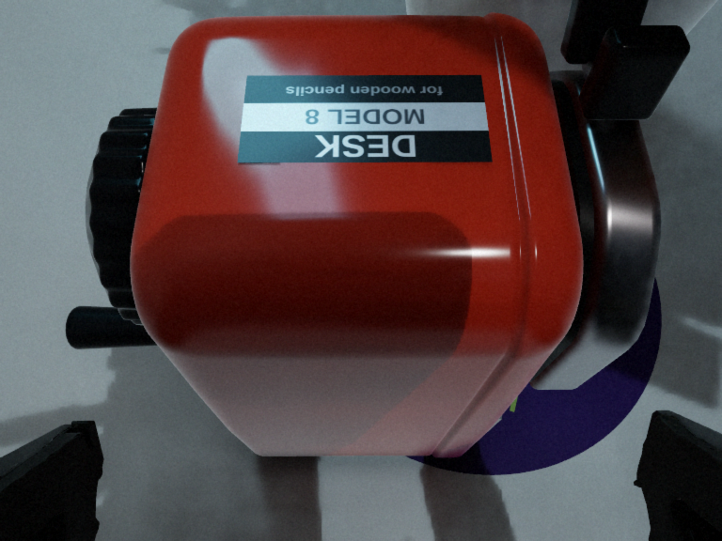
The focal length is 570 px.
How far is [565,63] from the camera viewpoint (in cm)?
15.6

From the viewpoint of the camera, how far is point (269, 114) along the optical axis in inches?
3.24

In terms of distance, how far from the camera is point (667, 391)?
18.1cm

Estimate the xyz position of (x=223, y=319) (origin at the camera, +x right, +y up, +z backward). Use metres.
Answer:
(-0.018, -0.007, -0.076)

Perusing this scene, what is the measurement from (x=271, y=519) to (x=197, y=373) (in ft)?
0.31

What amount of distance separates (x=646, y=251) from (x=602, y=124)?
2.1cm

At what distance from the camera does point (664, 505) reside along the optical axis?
3.43 inches

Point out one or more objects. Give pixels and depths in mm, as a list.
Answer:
- red pencil sharpener (470, 263): 74 mm

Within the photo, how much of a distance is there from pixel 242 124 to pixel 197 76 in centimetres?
1.2

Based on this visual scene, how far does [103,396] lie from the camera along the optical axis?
7.11 inches

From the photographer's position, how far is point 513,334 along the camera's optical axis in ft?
0.26

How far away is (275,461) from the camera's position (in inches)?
6.77

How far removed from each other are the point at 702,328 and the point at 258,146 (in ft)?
0.57

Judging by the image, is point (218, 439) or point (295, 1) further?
point (295, 1)

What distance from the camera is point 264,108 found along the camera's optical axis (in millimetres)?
83

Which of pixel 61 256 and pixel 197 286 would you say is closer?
pixel 197 286

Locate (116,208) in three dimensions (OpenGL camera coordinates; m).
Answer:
(-0.038, 0.009, -0.088)
